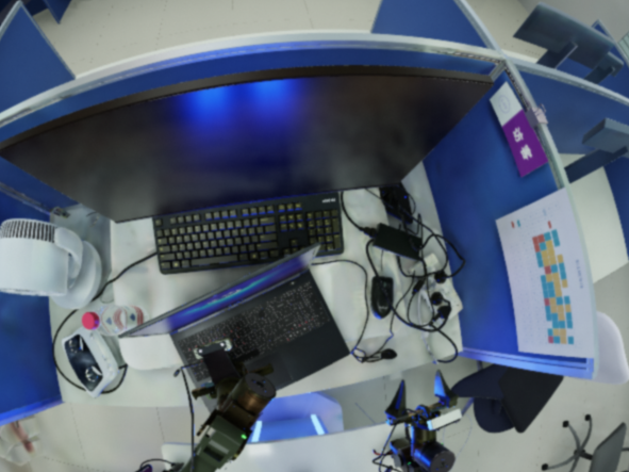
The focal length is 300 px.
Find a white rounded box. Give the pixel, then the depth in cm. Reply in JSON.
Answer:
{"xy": [99, 372], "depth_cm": 57.6}

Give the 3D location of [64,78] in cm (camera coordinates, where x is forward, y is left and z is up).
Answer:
(74.4, 91.7, 59.3)

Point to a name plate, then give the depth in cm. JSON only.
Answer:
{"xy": [510, 107], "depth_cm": 47.7}

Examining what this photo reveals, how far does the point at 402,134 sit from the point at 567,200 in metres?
0.319

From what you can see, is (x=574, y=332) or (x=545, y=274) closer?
(x=574, y=332)

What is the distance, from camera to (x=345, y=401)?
54.79 inches

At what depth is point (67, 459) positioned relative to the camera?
1.054m

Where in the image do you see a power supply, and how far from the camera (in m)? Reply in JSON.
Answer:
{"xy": [387, 237], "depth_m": 0.723}

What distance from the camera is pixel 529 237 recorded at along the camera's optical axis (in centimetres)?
49.8

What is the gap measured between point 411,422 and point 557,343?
33.7 centimetres

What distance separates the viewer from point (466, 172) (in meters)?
0.679

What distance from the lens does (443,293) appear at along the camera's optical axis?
768 millimetres

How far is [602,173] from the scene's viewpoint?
41.26 inches

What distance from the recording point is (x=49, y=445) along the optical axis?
1.049 meters

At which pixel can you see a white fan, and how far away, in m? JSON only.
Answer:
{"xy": [72, 275], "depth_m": 0.602}

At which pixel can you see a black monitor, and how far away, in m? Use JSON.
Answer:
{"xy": [279, 120], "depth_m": 0.329}

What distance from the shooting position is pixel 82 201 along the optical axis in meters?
0.405

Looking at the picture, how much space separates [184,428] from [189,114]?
1583 millimetres

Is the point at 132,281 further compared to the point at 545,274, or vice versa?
the point at 132,281

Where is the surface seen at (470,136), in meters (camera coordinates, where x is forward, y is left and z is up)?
(0.633, -0.376, 0.232)

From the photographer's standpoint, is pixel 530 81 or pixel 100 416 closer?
pixel 530 81

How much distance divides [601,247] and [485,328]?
0.925 metres
